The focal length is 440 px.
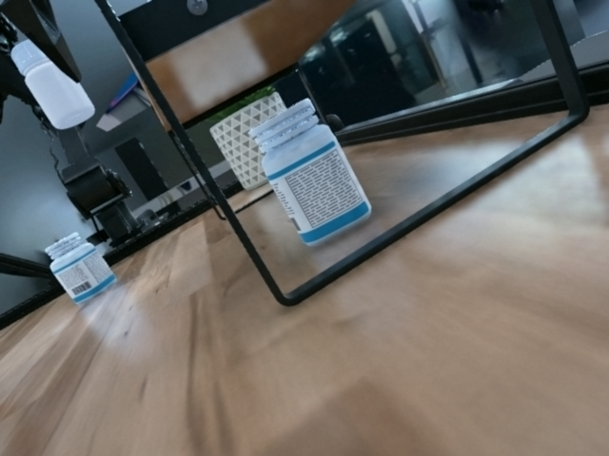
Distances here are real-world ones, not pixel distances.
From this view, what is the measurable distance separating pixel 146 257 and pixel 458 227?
0.56 meters

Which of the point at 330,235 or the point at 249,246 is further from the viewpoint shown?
the point at 330,235

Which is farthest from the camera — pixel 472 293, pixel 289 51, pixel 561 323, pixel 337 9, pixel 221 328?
pixel 289 51

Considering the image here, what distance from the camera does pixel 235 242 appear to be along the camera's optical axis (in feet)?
1.39

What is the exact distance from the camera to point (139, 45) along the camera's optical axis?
0.18 meters

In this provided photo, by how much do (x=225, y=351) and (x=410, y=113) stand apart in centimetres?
34.8

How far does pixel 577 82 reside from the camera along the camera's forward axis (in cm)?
23.4

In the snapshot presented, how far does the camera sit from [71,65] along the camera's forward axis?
1.108 feet

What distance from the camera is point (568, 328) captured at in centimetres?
11.0

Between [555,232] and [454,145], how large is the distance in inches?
7.60

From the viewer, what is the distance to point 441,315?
0.14 m

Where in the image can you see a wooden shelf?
[233,38]

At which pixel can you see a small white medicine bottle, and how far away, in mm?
(43,74), 331 mm

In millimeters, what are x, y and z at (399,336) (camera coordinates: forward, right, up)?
(144, 31, -35)

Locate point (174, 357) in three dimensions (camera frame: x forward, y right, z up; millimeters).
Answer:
(230, -67, -67)

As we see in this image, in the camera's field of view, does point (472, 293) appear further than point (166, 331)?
No

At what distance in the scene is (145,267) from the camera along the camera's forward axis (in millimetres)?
581

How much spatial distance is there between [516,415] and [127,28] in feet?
0.63

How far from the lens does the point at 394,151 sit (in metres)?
0.43
